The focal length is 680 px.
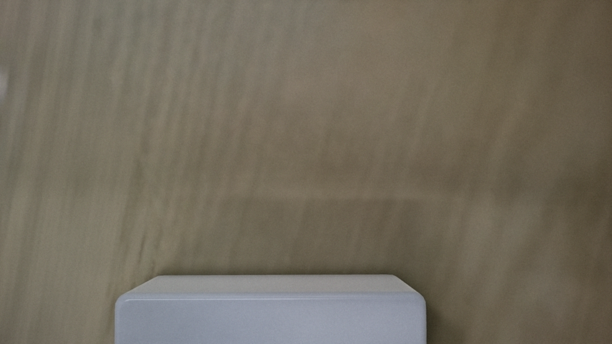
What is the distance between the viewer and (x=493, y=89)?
0.503 ft

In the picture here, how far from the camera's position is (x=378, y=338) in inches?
4.78

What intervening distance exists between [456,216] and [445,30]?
0.137 feet

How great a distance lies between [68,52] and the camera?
0.499 ft

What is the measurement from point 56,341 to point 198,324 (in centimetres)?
4.7

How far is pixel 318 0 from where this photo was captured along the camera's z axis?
0.153 meters

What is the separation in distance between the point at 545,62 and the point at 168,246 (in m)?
0.094

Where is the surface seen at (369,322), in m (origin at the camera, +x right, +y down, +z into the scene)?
(0.011, 0.027, 0.122)

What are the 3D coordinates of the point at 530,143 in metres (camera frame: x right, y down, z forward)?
(0.050, -0.006, 0.153)

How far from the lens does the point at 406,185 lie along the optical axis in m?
0.152

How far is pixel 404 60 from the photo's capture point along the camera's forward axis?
6.03 inches

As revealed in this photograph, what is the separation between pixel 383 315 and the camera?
0.122 metres

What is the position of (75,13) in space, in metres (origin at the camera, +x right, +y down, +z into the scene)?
(-0.051, -0.035, 0.152)

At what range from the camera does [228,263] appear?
5.95 inches

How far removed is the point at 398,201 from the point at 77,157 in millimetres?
72

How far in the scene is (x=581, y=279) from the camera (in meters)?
0.152

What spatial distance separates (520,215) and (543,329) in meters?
0.026

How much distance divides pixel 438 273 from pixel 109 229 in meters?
0.073
